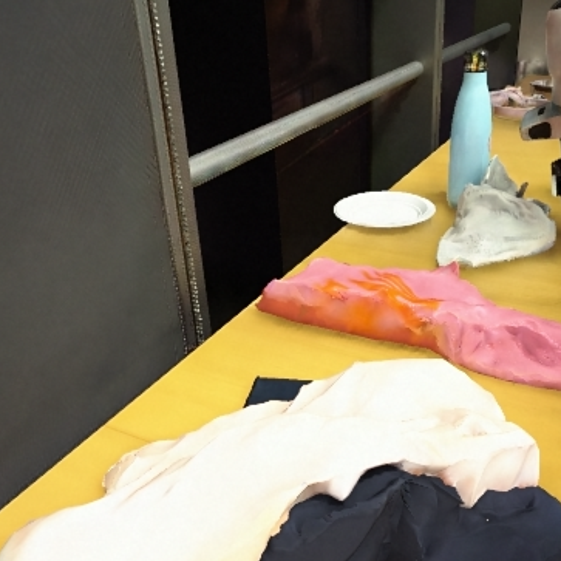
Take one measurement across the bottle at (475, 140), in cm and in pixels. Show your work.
Physical size ~ 6.8 cm
Edges: (450, 139), (491, 141)
Size in the image = sqrt((491 - 450)**2 + (141 - 139)**2) = 41 px
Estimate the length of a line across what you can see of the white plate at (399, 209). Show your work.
Physical size ~ 17.3 cm
Edges: (334, 209), (435, 209)
Size in the image = 435 - 334 = 101 px
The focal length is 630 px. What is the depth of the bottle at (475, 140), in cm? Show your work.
Depth = focal length * physical size / size in the image = 630 * 6.8 / 41 = 104.5 cm
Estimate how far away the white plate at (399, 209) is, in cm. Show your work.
Depth = focal length * physical size / size in the image = 630 * 17.3 / 101 = 107.9 cm
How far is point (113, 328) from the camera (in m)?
0.680
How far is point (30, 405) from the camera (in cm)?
59.7
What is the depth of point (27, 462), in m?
0.605
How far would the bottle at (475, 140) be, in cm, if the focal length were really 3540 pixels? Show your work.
Depth = focal length * physical size / size in the image = 3540 * 6.8 / 41 = 587.1 cm
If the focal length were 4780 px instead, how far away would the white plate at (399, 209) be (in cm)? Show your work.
Depth = focal length * physical size / size in the image = 4780 * 17.3 / 101 = 818.8 cm
